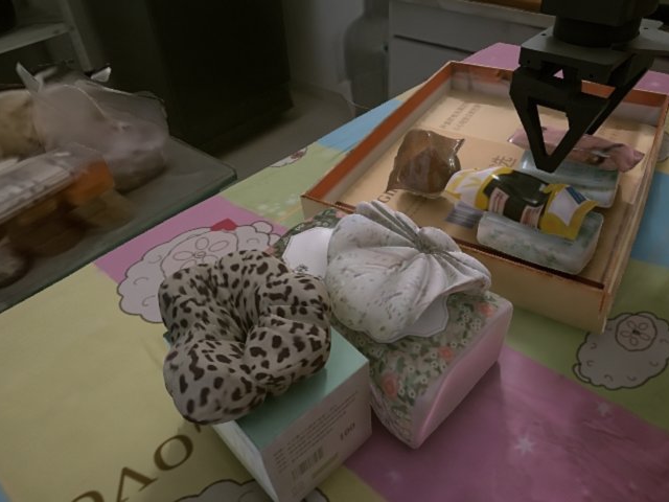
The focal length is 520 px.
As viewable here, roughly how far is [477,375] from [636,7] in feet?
0.849

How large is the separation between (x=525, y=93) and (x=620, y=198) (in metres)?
0.138

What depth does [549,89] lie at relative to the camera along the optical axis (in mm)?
371

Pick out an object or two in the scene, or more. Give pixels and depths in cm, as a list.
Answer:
- leopard print scrunchie [231,352]: 23.6 cm
- pocket tissue pack [562,256]: 36.9 cm
- translucent brown packet [436,152]: 42.0 cm
- white floral scrunchie [389,253]: 29.5 cm
- pink packet [628,159]: 41.8 cm

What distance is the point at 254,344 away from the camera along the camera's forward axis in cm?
23.0

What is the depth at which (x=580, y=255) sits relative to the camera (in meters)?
0.363

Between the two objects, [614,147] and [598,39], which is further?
[614,147]

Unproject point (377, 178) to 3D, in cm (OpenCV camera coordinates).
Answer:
(4.1, -6.9, 49.3)

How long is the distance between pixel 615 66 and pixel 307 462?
31.6 centimetres

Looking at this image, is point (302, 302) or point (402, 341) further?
point (402, 341)

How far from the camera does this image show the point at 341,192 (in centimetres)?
47.3

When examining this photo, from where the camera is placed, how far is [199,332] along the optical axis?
0.247m

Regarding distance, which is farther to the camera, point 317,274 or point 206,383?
point 317,274

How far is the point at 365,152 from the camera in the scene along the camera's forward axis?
49.2 cm

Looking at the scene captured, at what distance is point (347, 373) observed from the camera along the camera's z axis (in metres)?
0.250

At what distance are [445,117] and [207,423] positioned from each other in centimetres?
45.1

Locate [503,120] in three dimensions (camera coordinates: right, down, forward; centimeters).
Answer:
(18.1, -14.0, 55.8)

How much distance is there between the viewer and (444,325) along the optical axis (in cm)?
27.9
